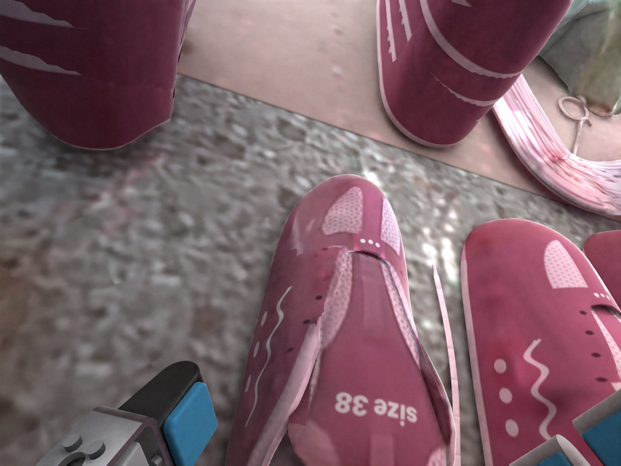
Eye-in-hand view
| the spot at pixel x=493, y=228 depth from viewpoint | 12 inches |
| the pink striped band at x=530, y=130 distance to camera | 16 inches |
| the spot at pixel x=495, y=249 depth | 11 inches |
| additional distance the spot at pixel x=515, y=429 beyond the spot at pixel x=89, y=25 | 3 inches |
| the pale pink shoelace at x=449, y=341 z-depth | 11 inches |
